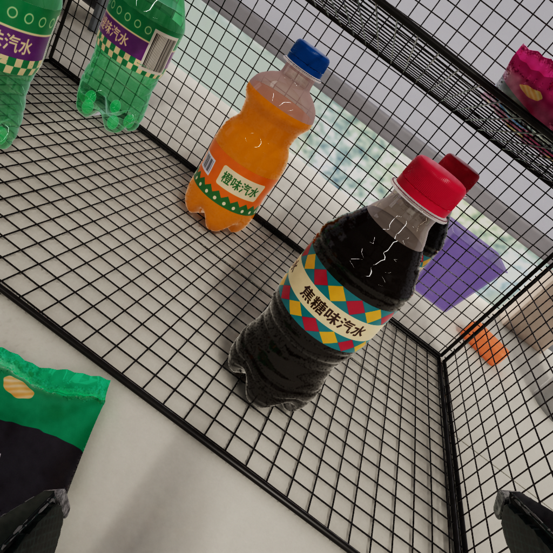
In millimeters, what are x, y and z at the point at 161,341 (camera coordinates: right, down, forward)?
(-65, 37, 263)

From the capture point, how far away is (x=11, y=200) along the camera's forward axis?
0.279m

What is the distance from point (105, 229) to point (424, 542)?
26.9cm

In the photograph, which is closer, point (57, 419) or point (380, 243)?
point (57, 419)

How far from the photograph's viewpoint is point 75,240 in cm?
28.6

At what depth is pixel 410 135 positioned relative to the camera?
2.527 ft

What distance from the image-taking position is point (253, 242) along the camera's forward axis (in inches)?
16.52

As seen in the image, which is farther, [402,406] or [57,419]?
[402,406]

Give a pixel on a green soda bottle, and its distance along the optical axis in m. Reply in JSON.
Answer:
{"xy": [140, 40], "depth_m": 0.366}

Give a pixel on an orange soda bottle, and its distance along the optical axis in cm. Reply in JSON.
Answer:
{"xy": [281, 101], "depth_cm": 32.6}

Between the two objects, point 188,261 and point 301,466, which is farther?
point 188,261

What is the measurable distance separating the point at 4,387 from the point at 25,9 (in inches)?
7.67

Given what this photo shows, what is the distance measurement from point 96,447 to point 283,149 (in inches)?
9.66

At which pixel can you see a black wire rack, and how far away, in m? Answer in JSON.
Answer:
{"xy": [308, 517], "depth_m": 0.225}

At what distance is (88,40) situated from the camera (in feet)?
1.891

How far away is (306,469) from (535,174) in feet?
0.961

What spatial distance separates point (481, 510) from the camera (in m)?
0.315

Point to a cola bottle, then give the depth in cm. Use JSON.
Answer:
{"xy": [344, 285], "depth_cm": 21.5}

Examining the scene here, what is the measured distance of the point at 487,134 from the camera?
1.225 feet

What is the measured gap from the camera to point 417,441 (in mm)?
329

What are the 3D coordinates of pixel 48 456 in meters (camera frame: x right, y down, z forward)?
(-0.079, 0.063, 0.162)
